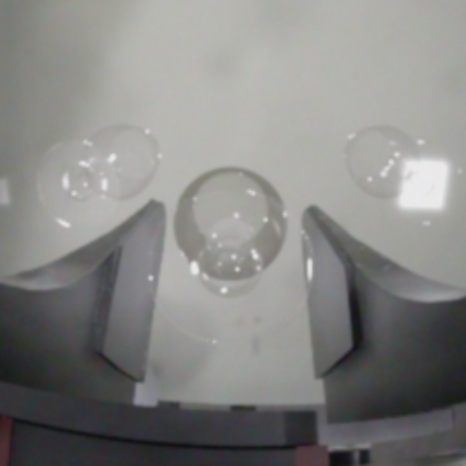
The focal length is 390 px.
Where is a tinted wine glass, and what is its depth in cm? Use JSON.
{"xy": [251, 288], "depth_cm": 13.1}
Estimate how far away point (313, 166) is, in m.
0.327
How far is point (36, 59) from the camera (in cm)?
30.4
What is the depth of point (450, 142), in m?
0.316
